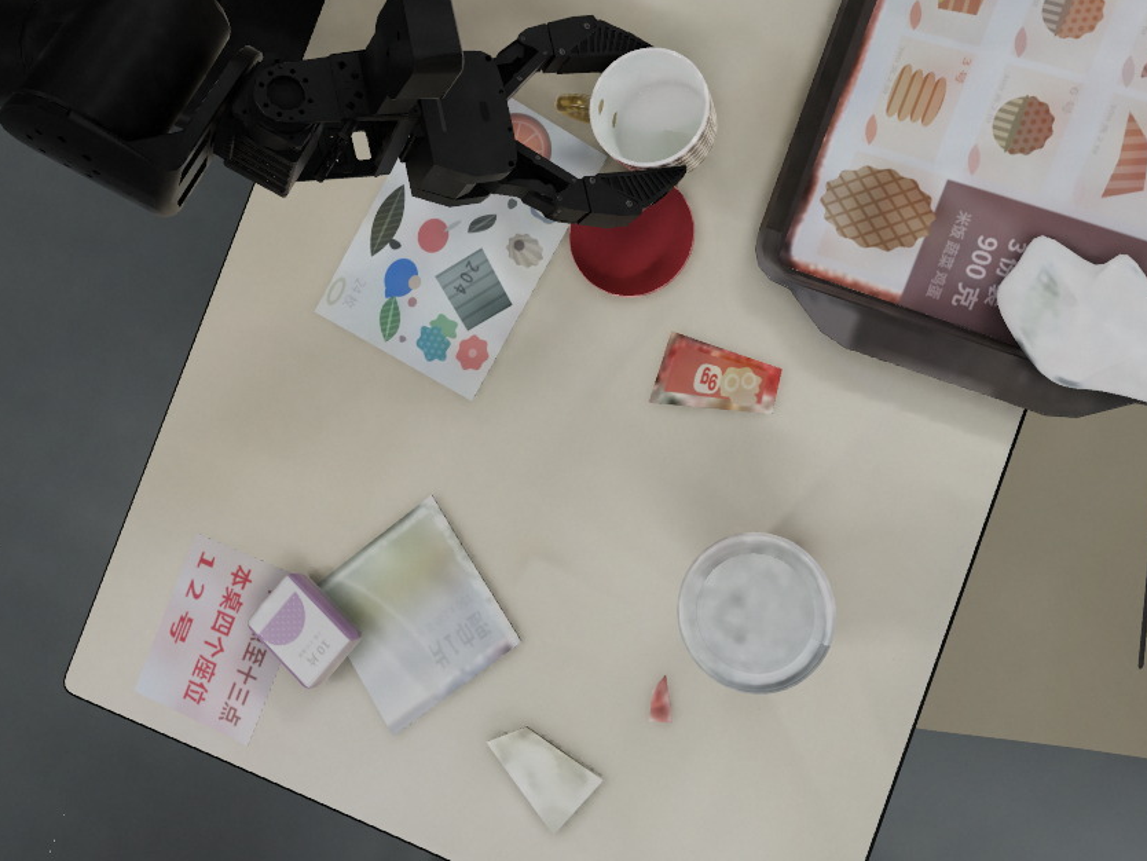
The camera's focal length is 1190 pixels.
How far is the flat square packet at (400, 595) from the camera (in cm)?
84.7
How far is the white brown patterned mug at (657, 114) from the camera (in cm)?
79.6
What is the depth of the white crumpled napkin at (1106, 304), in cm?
77.0
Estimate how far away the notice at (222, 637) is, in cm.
87.9
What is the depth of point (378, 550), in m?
0.858
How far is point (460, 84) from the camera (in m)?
0.713
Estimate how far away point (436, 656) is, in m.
0.836
